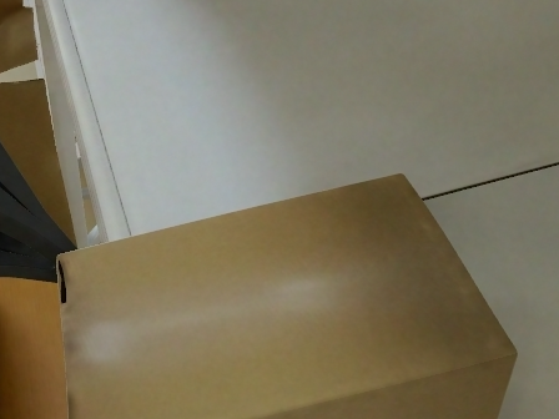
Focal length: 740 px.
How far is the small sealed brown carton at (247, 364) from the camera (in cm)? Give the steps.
True size ≈ 16.6 cm
Edge pixels: (67, 404), (491, 310)
Size in pixels = sqrt((491 - 67)^2 + (404 - 310)^2) = 434 px
Distance = focal length * true size / size in pixels = 740 * 16.6 / 434 = 28.3 cm
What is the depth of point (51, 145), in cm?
114.6
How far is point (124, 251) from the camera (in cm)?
33.1
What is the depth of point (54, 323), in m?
0.82
